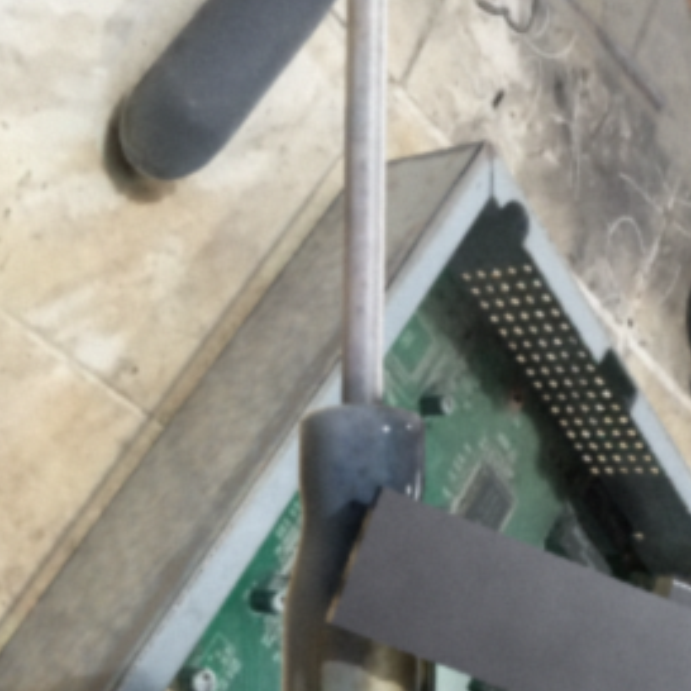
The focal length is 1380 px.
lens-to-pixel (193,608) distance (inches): 10.0
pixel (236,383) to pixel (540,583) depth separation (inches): 5.6
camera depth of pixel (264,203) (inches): 13.2
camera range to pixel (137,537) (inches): 10.9
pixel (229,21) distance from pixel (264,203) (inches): 1.8
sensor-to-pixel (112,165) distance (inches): 12.0
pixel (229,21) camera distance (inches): 12.0
